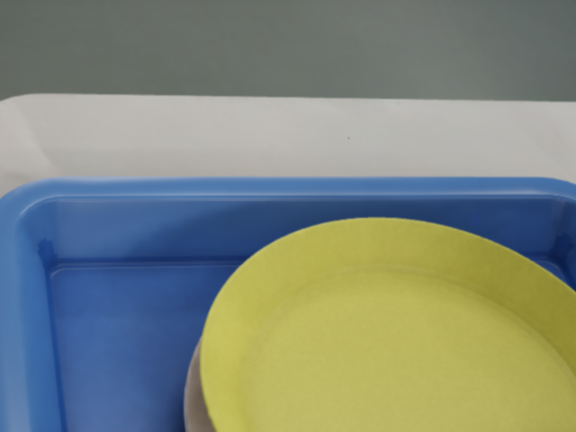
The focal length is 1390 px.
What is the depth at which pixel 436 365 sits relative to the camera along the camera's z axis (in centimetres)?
57.4

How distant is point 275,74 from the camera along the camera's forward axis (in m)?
1.990

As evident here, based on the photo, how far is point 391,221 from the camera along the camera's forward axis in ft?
1.994

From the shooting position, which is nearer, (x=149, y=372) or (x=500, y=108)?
(x=149, y=372)

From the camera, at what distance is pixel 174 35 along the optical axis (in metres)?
2.010

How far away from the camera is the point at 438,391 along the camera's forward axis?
1.849 ft

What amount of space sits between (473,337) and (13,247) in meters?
0.199

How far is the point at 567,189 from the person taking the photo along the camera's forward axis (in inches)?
26.92

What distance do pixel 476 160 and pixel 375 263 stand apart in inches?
5.98

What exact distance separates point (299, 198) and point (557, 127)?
0.196 meters

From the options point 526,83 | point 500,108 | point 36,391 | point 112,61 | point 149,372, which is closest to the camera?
point 36,391

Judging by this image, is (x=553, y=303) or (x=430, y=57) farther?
(x=430, y=57)

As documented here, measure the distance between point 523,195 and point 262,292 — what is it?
165mm

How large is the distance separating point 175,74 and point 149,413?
1.406 m

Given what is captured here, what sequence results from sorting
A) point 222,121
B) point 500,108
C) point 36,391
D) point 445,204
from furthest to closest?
point 500,108, point 222,121, point 445,204, point 36,391

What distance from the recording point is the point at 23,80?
187.4 cm

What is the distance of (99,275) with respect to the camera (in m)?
0.622

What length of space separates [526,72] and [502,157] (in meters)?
1.404

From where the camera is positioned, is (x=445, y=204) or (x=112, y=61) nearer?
(x=445, y=204)

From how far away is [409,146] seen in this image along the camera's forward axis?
2.404 ft

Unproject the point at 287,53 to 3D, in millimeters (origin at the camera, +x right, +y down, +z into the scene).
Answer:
(-1, -238, 2031)

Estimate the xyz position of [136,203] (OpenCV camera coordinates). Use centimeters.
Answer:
(-6.8, -0.5, 62.2)

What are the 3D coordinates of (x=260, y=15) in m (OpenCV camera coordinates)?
(-0.041, -0.301, 2.086)
